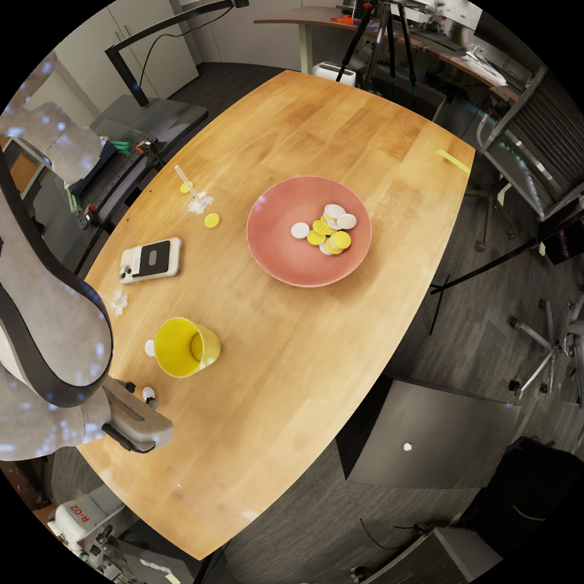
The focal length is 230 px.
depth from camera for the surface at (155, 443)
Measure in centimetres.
21.1
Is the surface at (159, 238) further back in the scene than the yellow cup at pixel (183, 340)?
Yes
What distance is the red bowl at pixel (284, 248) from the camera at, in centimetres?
36.2
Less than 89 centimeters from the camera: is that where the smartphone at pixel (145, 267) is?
Yes
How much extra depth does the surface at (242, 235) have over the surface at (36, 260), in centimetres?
29.3
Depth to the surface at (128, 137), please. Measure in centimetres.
45.7
